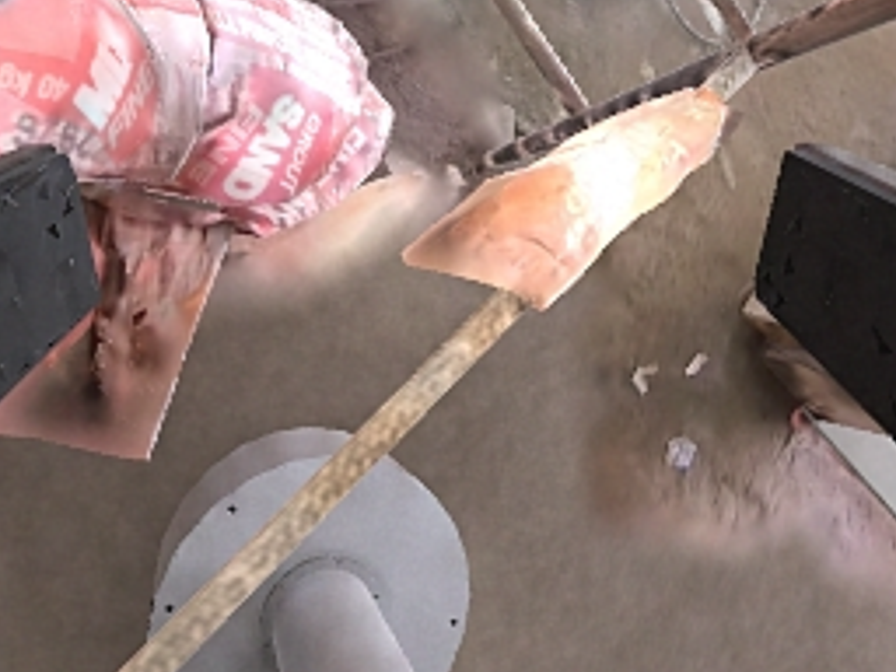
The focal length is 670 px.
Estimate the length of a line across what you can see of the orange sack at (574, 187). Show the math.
Physical size ≈ 11.6 cm
Opposite edges: (546, 154), (615, 237)
Size in pixels = √((615 − 546)² + (237 − 154)²) = 108 px
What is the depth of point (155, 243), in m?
0.993
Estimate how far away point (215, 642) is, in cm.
100.5
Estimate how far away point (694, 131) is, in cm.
71.7
